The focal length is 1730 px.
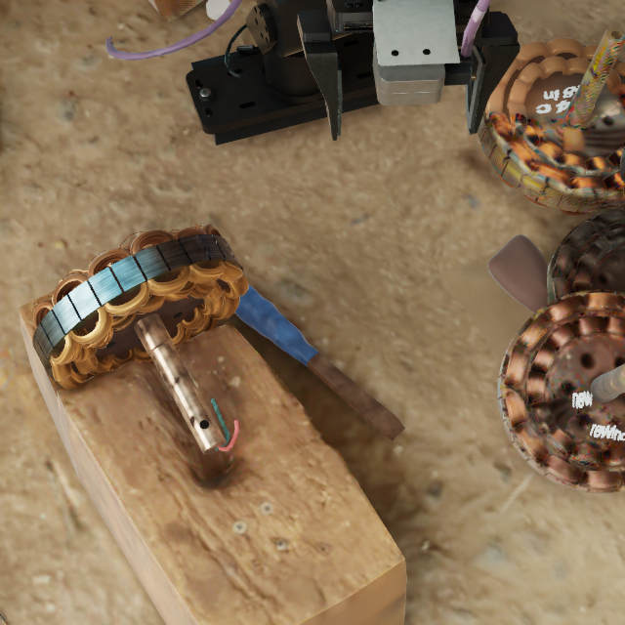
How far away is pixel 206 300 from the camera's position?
1.30m

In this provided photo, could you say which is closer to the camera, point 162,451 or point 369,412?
point 162,451

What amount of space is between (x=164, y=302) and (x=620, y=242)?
407mm

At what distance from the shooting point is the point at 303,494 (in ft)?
4.13

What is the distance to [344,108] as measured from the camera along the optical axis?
62.11 inches

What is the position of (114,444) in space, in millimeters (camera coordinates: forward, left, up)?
(1283, 147, -98)

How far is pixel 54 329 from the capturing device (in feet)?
4.08

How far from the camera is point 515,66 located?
154.7cm

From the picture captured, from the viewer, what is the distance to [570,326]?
1.37m

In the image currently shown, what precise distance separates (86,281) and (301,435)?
7.79 inches

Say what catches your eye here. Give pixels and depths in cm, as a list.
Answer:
- stator (190,288): 125.8 cm
- chisel (255,310): 145.4 cm

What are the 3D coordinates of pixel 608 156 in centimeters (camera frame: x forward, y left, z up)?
(152.6, -26.1, 13.7)

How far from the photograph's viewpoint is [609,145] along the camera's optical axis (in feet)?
5.04

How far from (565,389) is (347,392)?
0.18 m

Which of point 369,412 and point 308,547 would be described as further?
point 369,412

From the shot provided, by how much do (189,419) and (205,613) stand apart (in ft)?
0.48

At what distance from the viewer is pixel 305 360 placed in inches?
56.72
